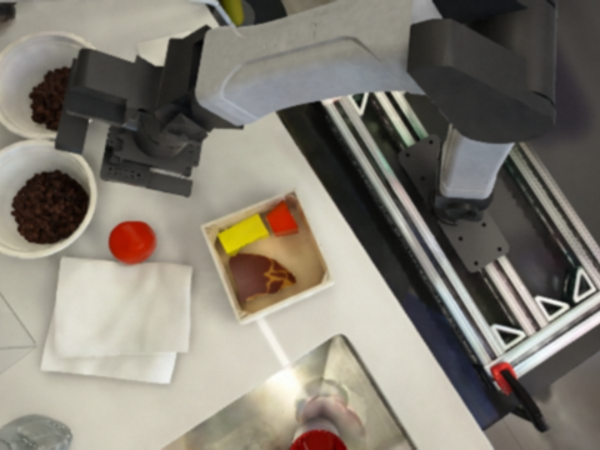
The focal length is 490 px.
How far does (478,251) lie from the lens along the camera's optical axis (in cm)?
67.4

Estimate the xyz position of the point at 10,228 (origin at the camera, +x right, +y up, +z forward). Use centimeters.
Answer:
(-38.0, -0.4, 67.4)

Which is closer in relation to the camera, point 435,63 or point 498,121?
point 435,63

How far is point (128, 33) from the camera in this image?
0.745 metres

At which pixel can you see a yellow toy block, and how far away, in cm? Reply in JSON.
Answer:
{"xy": [249, 234], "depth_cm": 65.5}

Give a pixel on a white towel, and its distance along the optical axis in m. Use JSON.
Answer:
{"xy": [116, 300], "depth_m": 0.652}

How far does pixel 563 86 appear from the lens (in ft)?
2.529

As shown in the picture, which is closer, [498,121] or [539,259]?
[498,121]

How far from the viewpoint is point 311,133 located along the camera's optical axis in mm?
757

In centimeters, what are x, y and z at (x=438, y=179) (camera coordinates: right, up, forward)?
(16.5, 5.5, 58.1)

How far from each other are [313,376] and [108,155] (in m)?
0.475

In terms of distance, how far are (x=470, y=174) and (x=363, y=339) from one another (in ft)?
0.921

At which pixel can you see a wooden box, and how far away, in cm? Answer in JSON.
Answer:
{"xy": [311, 260], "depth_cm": 67.6}

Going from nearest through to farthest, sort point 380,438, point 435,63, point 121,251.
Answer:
1. point 435,63
2. point 121,251
3. point 380,438

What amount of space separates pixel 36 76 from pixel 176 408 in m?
0.500

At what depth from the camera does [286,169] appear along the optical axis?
706 mm

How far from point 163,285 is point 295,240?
184 millimetres

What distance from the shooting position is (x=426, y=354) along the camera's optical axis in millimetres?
657

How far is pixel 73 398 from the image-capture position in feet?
2.130

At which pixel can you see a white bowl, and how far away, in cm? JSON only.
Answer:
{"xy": [28, 158], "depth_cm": 67.2}

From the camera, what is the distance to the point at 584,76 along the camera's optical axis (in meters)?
0.774
